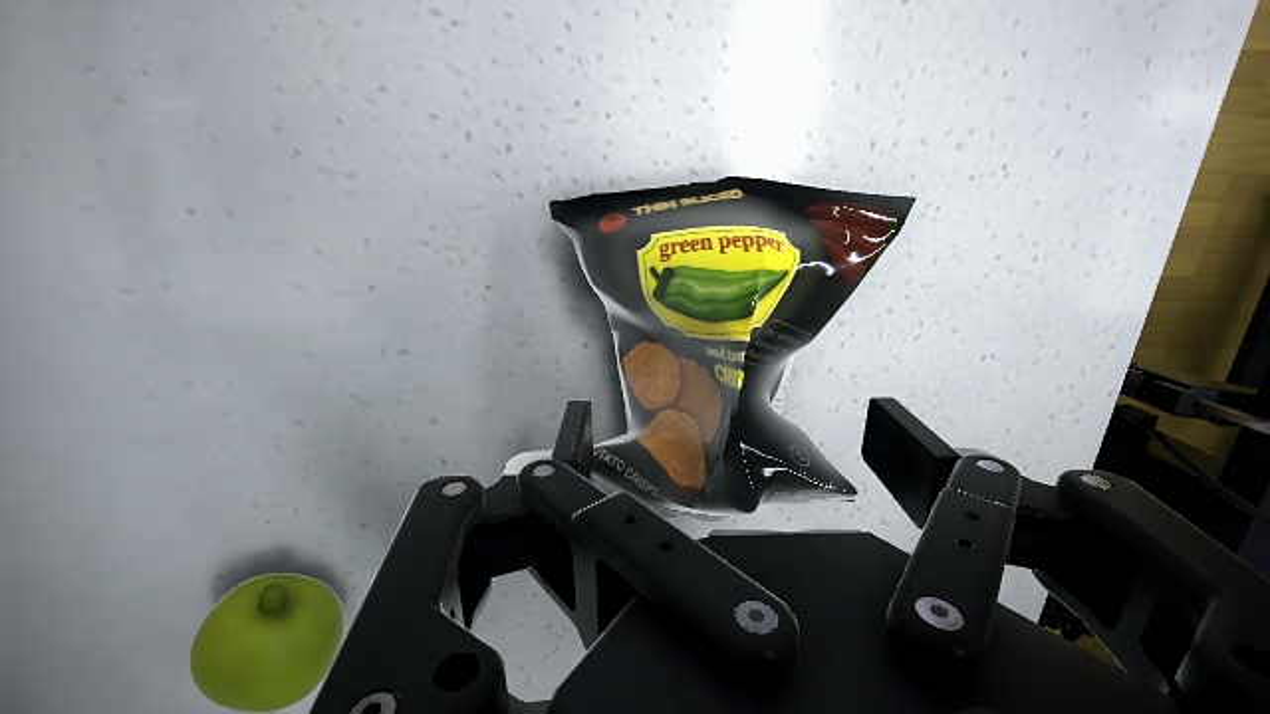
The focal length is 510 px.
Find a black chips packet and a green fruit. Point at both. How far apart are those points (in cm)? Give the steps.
Black chips packet: pixel (721, 441), depth: about 16.5 cm
Green fruit: pixel (270, 645), depth: about 21.6 cm
Offset across the image: about 20.6 cm
Depth offset = 21.6 - 16.5 = 5.1 cm
Total distance = sqrt(offset across the image^2 + depth offset^2) = sqrt(20.6^2 + 5.1^2) = 21.2 cm
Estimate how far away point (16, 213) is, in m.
0.196
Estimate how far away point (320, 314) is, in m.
0.217
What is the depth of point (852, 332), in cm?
23.7
